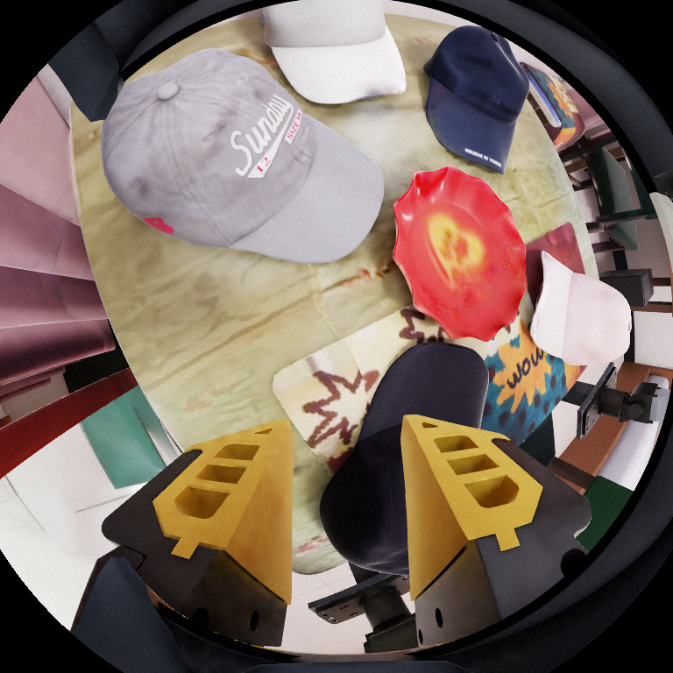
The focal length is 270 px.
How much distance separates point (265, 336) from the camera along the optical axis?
251 millimetres

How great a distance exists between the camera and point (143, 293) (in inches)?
8.57

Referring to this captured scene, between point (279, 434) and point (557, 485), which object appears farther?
point (279, 434)

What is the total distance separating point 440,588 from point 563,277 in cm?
45.8

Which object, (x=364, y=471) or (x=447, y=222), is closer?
(x=364, y=471)

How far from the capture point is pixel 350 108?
24.9 cm

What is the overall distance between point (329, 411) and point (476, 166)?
14.67 inches

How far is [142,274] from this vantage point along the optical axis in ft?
0.707

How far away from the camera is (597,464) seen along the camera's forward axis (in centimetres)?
93.4

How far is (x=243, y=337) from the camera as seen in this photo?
24.6 centimetres

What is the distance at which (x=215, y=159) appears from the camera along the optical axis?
0.154 meters

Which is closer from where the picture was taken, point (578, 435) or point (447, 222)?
point (447, 222)

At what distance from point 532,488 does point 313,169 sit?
0.787 feet

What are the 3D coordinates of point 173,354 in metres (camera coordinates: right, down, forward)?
(-0.156, 0.017, 0.230)

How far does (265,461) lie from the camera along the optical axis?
61 millimetres

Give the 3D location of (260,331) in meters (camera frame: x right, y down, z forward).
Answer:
(-0.071, -0.005, 0.250)
